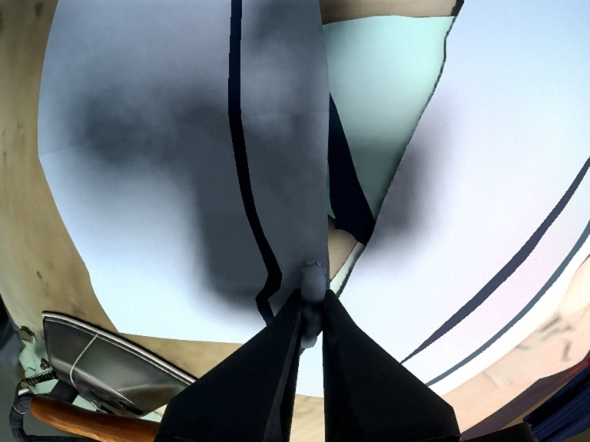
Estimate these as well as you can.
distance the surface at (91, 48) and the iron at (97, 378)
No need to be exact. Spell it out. twenty-six centimetres
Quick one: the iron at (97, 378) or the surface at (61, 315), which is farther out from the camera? the surface at (61, 315)
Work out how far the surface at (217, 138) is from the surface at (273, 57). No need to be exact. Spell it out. three centimetres
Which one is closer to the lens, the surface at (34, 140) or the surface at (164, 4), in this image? the surface at (164, 4)
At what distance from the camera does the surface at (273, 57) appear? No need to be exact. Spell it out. eight centimetres
